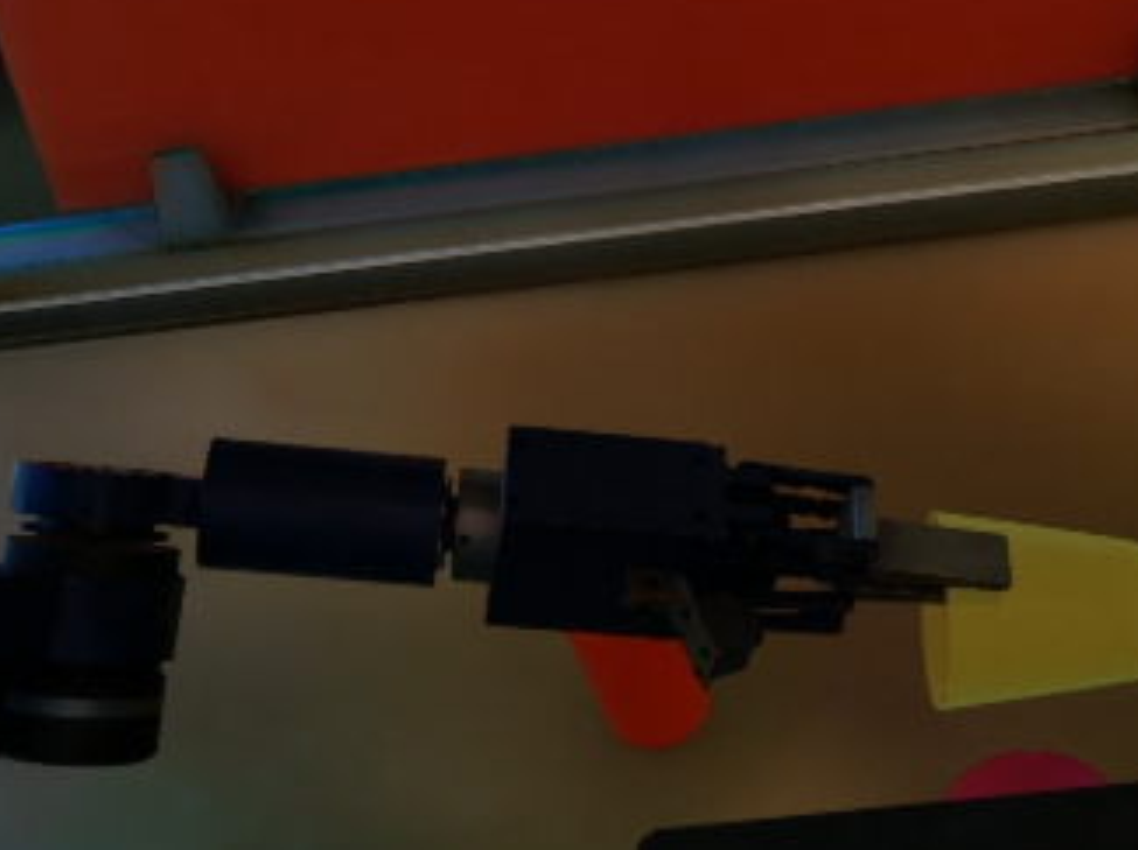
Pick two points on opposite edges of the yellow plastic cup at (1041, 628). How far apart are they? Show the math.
Physical span ≈ 6.4 cm
Endpoints: (1041, 528), (1041, 695)
Span in pixels = 695 − 528 = 167 px
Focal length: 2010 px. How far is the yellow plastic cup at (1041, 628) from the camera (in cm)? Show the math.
Depth = focal length × physical span / span in pixels = 2010 × 6.4 / 167 = 77.0 cm
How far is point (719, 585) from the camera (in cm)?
77.3
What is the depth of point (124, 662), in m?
0.708
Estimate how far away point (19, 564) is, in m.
0.712
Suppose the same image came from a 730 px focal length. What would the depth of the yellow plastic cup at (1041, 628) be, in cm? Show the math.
Depth = focal length × physical span / span in pixels = 730 × 6.4 / 167 = 28.0 cm
